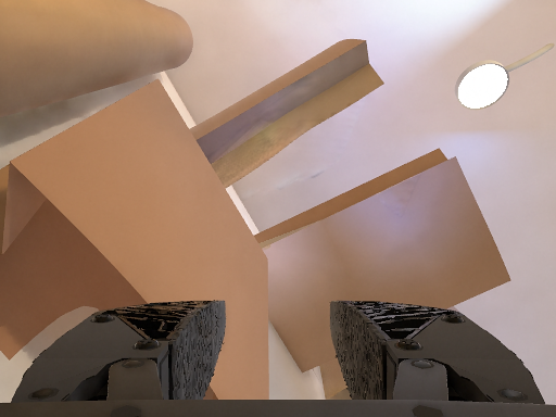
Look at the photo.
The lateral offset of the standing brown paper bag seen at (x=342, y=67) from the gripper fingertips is 0.076 m to the right.
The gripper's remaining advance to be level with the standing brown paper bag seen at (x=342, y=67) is 0.383 m.
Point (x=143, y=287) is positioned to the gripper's left.
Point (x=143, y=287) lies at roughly 0.206 m from the camera.
